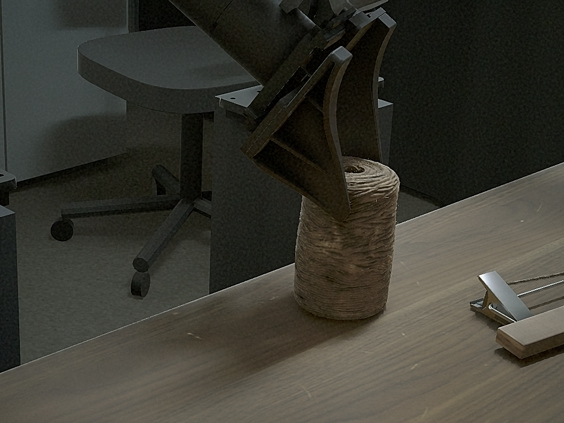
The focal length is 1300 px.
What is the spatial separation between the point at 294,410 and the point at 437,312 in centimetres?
18.3

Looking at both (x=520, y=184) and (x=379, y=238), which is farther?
(x=520, y=184)

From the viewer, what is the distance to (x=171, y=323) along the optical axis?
0.925 m

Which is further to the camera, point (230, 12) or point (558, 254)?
point (558, 254)

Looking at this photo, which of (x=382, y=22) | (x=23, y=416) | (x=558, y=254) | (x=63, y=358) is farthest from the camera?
(x=558, y=254)

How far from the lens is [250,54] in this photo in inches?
35.31

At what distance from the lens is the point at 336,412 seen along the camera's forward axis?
822 mm

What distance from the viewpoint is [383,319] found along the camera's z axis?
0.945 metres

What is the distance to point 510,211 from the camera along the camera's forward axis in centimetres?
115.2

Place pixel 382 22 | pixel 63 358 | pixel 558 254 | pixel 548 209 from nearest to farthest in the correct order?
pixel 63 358 < pixel 382 22 < pixel 558 254 < pixel 548 209

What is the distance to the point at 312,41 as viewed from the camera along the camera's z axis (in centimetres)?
86.6

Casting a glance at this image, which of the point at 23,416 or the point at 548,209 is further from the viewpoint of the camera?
the point at 548,209

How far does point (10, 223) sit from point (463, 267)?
0.382m

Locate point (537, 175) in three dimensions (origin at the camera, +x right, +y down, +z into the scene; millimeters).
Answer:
(244, -34, 1241)

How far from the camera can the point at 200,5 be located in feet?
2.946

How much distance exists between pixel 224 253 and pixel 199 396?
66.0cm

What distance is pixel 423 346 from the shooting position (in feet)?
2.986

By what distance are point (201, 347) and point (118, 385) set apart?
0.075 meters

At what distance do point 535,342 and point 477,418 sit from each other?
95 mm

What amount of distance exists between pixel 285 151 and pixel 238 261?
0.591 meters

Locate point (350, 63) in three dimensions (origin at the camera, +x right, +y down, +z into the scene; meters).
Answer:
(0.050, -0.108, 0.946)

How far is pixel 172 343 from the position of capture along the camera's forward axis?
2.943 feet

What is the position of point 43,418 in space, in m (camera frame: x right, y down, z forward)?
(-0.146, 0.128, 0.799)
